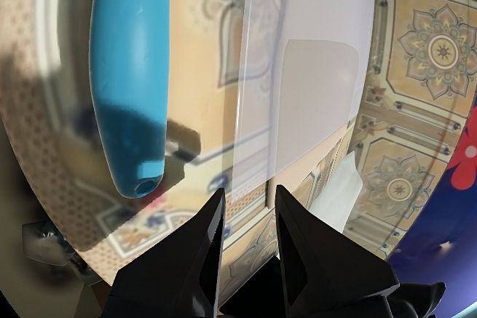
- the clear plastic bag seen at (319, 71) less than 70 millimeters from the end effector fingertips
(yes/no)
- no
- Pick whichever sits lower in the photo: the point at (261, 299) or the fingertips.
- The point at (261, 299) is lower in the photo.
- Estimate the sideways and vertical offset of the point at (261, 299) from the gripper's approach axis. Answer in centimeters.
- Go 1.8 centimeters to the right and 26.8 centimeters down.
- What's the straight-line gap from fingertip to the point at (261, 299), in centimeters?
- 26.9 centimeters, roughly.
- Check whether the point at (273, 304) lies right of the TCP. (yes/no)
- yes
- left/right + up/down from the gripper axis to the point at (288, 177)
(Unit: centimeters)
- The in-plane displacement from the gripper axis to the point at (288, 177) amounts to 4.3 centimeters to the right and 6.5 centimeters down.
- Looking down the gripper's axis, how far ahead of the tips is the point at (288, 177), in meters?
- I'd say 0.093 meters.
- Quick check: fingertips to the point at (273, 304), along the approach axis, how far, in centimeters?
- That'd be 0.8 centimeters.
